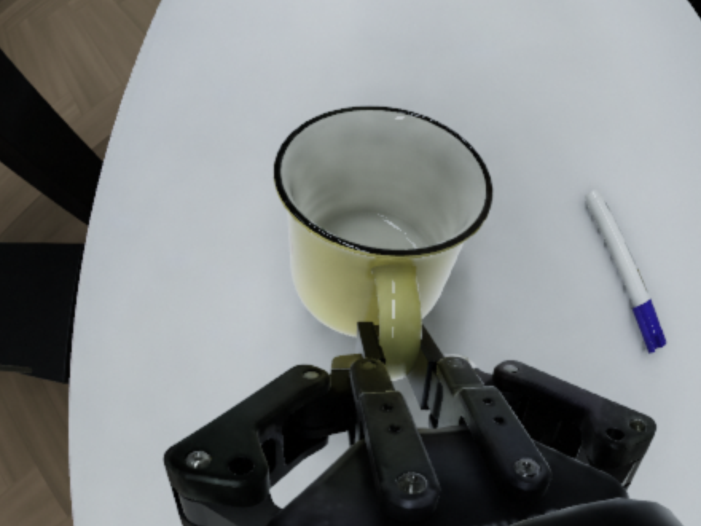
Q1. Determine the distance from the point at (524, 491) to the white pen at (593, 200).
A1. About 264 millimetres, straight-line.

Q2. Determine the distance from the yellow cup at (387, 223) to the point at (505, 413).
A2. About 172 millimetres, straight-line.

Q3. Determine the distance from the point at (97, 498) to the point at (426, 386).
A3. About 244 millimetres, straight-line.

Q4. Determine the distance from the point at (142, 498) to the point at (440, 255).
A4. About 241 millimetres, straight-line.

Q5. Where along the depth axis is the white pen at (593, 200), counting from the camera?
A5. Depth: 262 millimetres.

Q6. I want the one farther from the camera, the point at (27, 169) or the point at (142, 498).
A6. That's the point at (27, 169).

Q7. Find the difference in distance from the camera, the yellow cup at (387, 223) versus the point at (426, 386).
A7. Around 112 millimetres, I think.

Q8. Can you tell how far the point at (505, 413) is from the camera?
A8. Close to 91 millimetres.

